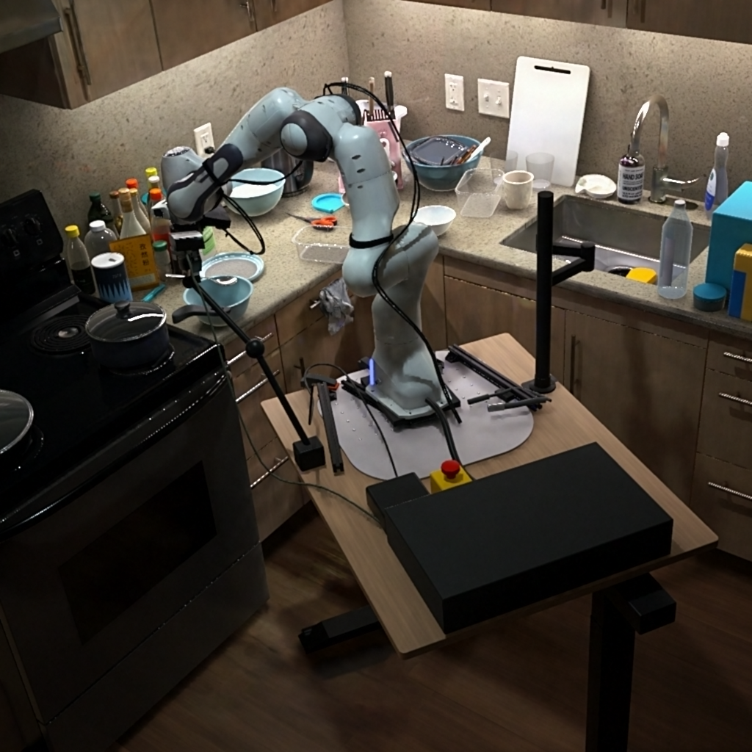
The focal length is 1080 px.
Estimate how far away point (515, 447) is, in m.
2.404
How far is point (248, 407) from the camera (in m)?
3.035
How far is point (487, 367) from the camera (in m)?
2.638
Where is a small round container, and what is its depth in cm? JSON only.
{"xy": [716, 297], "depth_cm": 272.3}
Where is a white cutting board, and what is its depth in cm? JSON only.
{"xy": [561, 104], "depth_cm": 335.9}
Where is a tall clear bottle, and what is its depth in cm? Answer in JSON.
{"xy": [669, 258], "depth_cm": 274.6}
